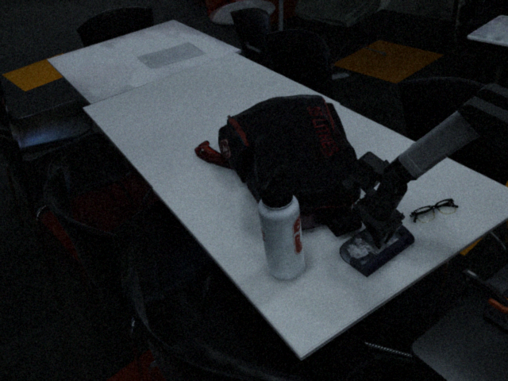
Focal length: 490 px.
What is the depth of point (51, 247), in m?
2.490
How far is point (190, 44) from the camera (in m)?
2.510
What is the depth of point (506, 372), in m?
0.821
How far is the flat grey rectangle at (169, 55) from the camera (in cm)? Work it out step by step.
True span: about 28.2 cm
Edge pixels: (143, 63), (197, 47)
Span in the image = sqrt((197 - 143)^2 + (63 - 47)^2) = 56 px
Depth = focal length * true span / span in the image = 490 * 28.2 / 56 = 246.8 cm
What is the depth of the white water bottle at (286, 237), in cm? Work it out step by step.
True span: about 8.8 cm
Edge pixels: (262, 241), (301, 236)
Span in the image = sqrt((301 - 262)^2 + (241 - 236)^2) = 39 px
Depth = focal length * true span / span in the image = 490 * 8.8 / 39 = 110.6 cm
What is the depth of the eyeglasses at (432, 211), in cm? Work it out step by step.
True span: about 11.8 cm
Edge pixels: (413, 218), (454, 204)
Span in the image = sqrt((454 - 413)^2 + (218 - 204)^2) = 43 px
Depth = focal length * true span / span in the image = 490 * 11.8 / 43 = 134.5 cm
